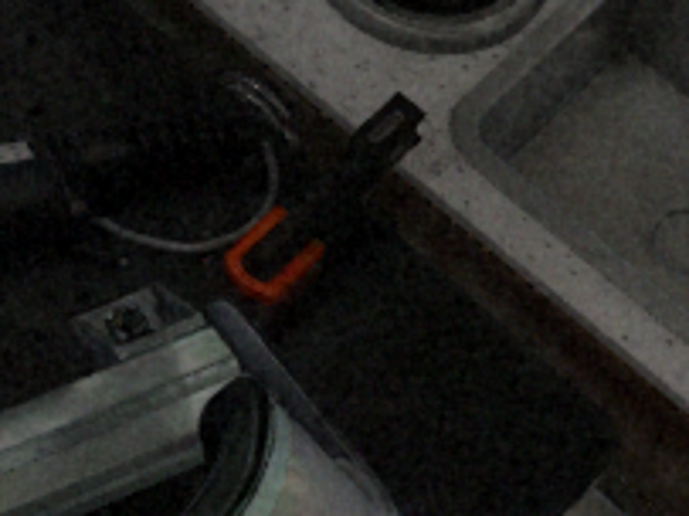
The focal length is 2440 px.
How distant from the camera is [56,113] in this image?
103.7 centimetres

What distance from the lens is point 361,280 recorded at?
103.7 cm

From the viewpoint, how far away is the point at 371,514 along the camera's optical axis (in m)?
0.83

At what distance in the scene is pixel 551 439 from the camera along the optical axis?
40.04 inches

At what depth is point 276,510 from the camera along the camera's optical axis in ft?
2.64

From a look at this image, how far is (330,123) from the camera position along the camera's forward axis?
125.2 centimetres

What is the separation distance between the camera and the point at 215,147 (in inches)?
40.21

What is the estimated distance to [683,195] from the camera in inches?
52.53

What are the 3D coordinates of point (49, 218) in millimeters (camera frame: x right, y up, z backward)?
(-120, 16, -993)
